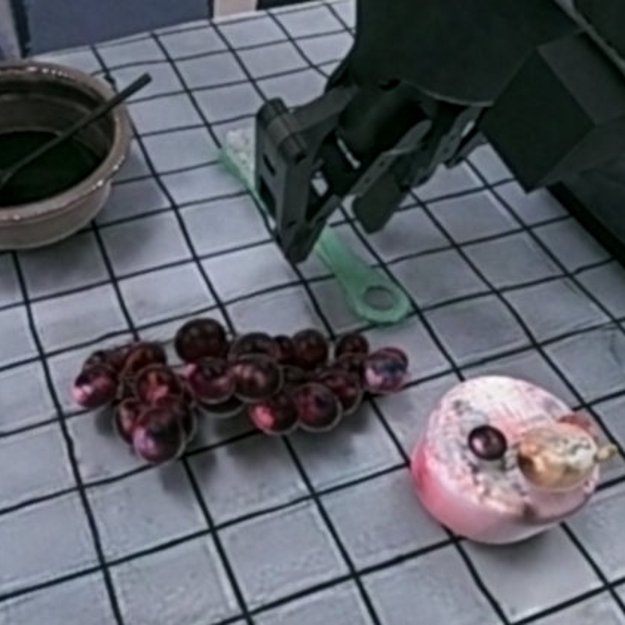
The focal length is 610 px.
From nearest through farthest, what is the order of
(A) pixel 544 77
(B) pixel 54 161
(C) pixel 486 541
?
(A) pixel 544 77
(C) pixel 486 541
(B) pixel 54 161

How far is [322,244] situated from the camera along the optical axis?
1.196ft

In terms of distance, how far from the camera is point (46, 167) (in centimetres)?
36.2

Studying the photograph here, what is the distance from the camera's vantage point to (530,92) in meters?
0.18

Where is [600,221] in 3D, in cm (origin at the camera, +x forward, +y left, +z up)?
(40.7, -15.4, 4.3)

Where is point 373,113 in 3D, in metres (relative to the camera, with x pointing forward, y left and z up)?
(0.251, -0.017, 0.069)

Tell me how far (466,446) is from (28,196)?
26.8cm

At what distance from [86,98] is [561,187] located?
0.28 meters

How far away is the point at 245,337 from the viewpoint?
269mm

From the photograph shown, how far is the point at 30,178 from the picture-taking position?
35.3 centimetres

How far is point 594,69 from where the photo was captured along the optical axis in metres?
0.18

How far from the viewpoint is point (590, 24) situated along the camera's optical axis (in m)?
0.18

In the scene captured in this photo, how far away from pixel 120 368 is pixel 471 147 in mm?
197

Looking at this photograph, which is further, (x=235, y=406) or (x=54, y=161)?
(x=54, y=161)

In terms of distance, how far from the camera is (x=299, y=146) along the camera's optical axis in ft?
0.79
